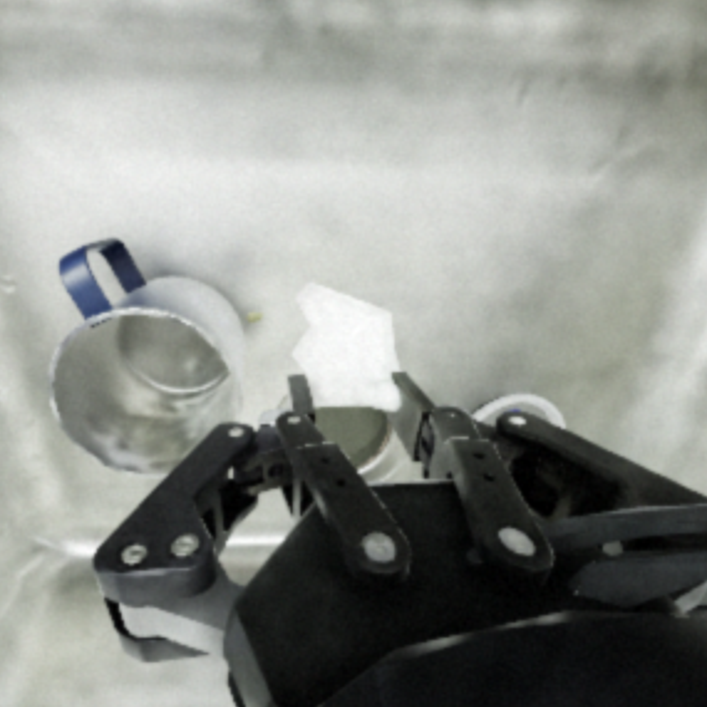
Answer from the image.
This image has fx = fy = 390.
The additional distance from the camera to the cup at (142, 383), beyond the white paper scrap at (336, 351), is 0.081 m.
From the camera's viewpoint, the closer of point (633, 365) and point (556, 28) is point (556, 28).
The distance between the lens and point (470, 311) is 0.308 m.
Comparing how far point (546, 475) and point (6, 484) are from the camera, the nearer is point (546, 475).
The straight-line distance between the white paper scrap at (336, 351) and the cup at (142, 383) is 0.165 m.
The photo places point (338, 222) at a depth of 0.267 m.
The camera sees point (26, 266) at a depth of 0.219 m.
